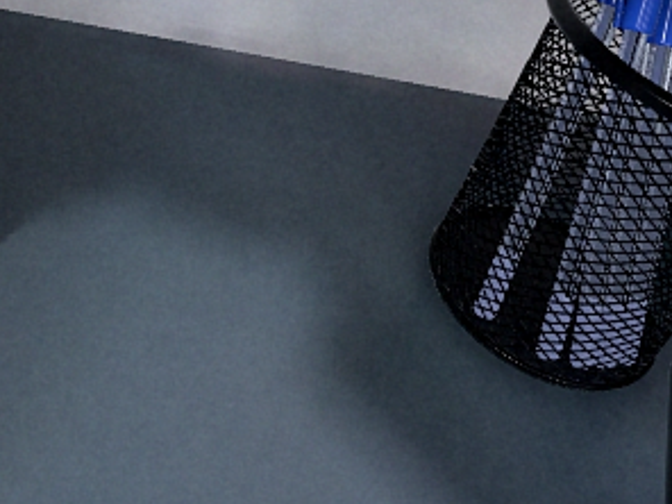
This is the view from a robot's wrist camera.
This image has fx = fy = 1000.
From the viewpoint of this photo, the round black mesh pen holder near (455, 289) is 0.313 m away.
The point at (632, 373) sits 0.306 m from the camera.
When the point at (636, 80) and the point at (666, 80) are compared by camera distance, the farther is the point at (666, 80).
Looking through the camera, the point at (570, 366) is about 0.293 m away.
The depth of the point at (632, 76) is 0.237 m.
